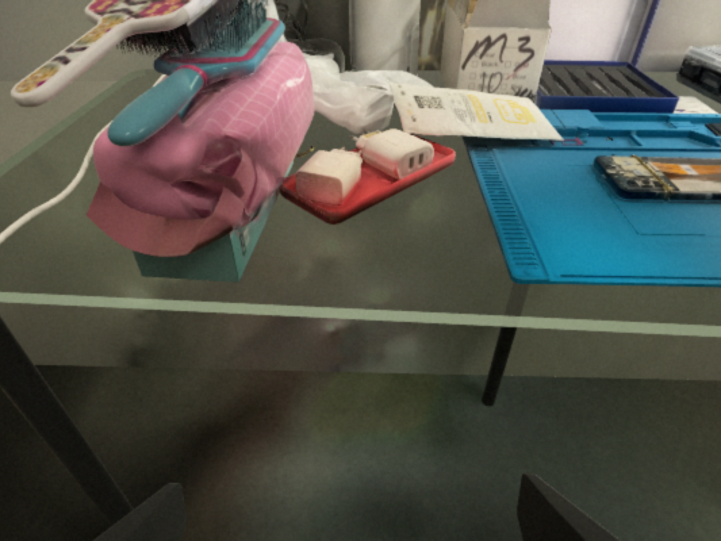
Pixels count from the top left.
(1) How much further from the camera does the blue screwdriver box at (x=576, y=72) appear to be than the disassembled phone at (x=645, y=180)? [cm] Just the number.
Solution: 23.1
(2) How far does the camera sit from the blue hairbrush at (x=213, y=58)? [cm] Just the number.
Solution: 33.8
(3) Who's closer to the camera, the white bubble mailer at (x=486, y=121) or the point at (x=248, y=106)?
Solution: point at (x=248, y=106)
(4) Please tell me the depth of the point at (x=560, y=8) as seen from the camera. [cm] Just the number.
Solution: 64.7
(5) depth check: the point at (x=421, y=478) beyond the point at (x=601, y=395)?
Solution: No.
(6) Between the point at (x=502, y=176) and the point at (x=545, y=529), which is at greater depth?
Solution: point at (x=502, y=176)
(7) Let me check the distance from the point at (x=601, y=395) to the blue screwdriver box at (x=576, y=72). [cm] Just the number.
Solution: 81.9
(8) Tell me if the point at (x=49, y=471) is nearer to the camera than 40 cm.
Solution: No.
